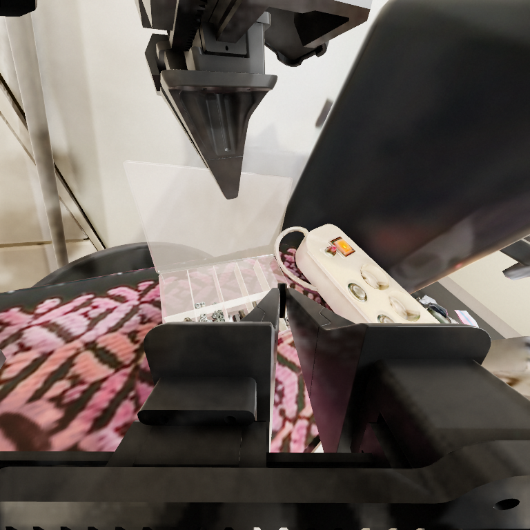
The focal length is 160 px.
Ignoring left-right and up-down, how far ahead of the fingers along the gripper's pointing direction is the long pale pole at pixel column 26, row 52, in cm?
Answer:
It's 18 centimetres.
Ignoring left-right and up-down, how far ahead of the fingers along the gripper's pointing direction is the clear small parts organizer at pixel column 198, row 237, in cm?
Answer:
It's 6 centimetres.
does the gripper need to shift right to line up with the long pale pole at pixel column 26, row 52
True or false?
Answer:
False
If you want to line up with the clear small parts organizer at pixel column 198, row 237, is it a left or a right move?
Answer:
I'm going with left.
